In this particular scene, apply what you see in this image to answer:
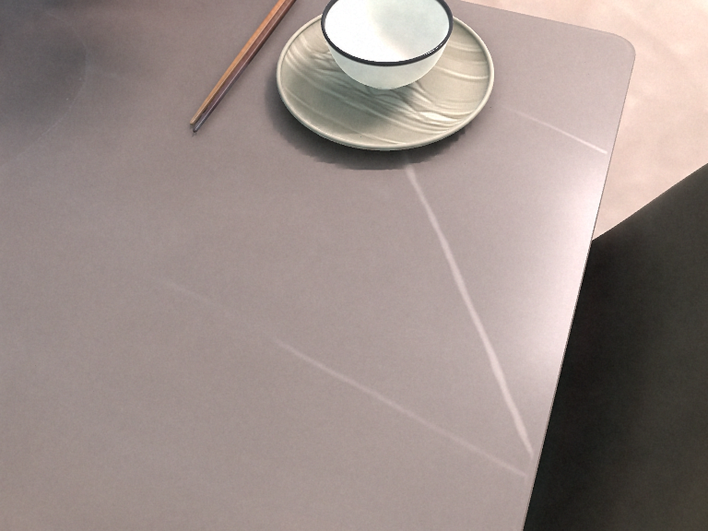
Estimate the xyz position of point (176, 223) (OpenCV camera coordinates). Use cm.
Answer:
(-14.6, -3.5, 51.1)

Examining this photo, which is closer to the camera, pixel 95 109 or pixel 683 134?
pixel 95 109

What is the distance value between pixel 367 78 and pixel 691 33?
1636mm

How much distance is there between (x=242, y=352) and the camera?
17.61 inches

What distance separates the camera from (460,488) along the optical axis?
393 mm

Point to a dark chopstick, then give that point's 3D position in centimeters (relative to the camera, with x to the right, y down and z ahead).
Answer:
[248,58], at (-10.4, -20.3, 60.7)

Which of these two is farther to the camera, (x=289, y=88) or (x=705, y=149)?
(x=705, y=149)

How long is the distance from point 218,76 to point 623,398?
46.6 cm

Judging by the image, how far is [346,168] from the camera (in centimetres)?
53.8

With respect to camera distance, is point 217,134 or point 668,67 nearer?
point 217,134

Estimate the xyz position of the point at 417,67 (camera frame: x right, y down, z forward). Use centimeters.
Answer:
(5.3, -16.7, 52.3)

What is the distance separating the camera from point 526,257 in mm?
484

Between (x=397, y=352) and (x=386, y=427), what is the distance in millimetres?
55

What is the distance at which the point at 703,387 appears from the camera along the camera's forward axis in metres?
0.38

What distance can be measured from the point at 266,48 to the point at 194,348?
1.087 ft

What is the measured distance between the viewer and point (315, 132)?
1.765 feet

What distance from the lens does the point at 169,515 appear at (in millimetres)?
389

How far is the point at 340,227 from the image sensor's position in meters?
0.50
